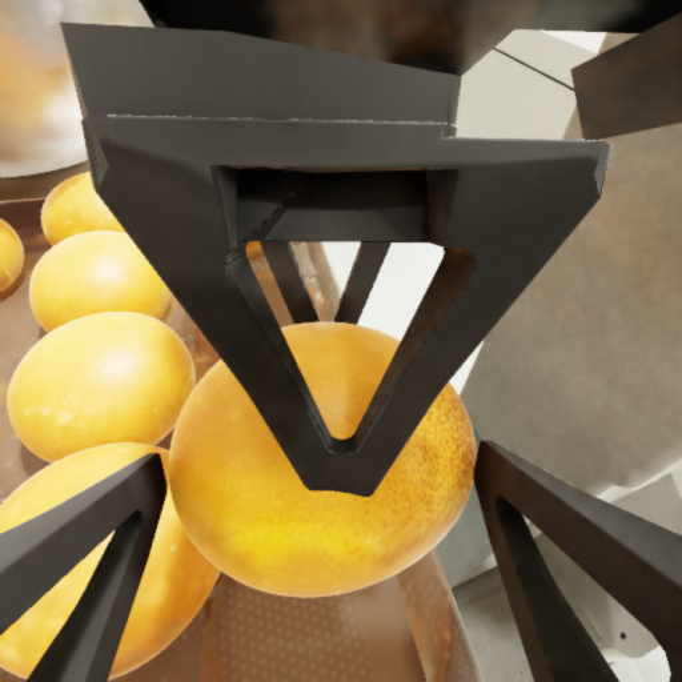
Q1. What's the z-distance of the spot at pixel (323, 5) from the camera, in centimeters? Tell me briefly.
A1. The depth is 6.4 centimeters.

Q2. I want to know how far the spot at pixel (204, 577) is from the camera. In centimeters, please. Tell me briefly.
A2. About 16.9 centimeters from the camera.

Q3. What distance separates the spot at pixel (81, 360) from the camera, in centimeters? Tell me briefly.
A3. Depth: 21.0 centimeters.

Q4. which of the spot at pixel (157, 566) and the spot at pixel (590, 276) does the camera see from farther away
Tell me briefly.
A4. The spot at pixel (590, 276) sits farther back.

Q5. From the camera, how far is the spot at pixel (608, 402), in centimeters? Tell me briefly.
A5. Somewhere near 27.8 centimeters.

